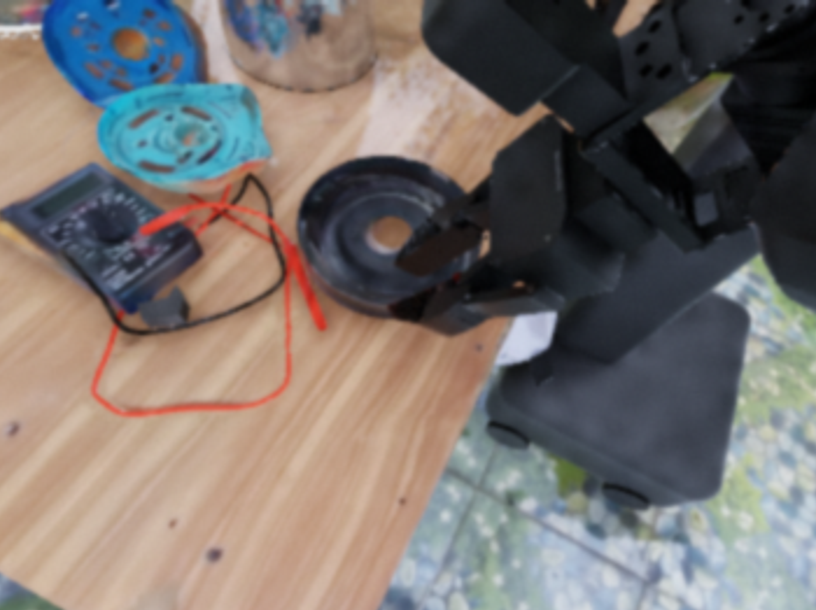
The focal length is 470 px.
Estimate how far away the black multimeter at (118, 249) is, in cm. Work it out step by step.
True size ≈ 12.4 cm
Endpoints: (35, 191), (167, 284)
Apparent size = √((167 - 35)² + (284 - 191)²) = 161 px
Distance = focal length · true size / apparent size = 470 · 12.4 / 161 = 36.2 cm
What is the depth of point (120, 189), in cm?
37.0
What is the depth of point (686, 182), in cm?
24.5
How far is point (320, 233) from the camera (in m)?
0.392
